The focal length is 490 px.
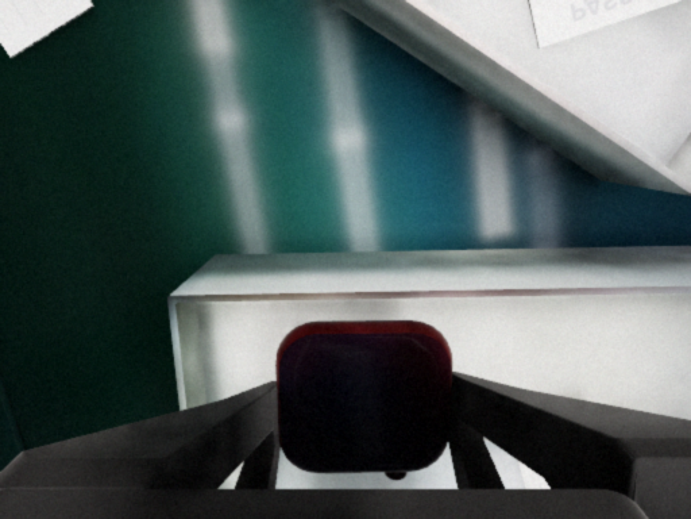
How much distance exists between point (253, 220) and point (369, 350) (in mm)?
81

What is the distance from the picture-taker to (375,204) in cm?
17.6

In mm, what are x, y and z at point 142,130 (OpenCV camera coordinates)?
(-70, -44, 170)

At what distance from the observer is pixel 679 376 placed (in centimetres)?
15.8

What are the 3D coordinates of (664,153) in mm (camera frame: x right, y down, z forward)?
(91, -30, 141)

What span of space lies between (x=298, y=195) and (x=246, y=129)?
0.029m

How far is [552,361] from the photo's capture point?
0.157m

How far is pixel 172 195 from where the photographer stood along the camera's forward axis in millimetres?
175

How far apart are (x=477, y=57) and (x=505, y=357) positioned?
0.089 metres

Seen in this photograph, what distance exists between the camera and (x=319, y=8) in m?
0.161

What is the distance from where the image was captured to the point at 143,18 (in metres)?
0.162

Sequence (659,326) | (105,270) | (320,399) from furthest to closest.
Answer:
(105,270)
(659,326)
(320,399)

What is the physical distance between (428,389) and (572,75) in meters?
0.094

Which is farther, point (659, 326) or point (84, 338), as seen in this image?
point (84, 338)

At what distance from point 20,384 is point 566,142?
0.711ft

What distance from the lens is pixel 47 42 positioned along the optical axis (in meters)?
0.164

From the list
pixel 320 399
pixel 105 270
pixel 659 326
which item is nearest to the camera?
pixel 320 399

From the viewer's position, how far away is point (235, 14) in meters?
0.161

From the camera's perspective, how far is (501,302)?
5.98 inches

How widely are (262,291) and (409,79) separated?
0.287ft

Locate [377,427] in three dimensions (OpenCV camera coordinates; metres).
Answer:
(0.008, 0.041, 0.120)

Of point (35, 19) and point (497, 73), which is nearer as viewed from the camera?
point (497, 73)
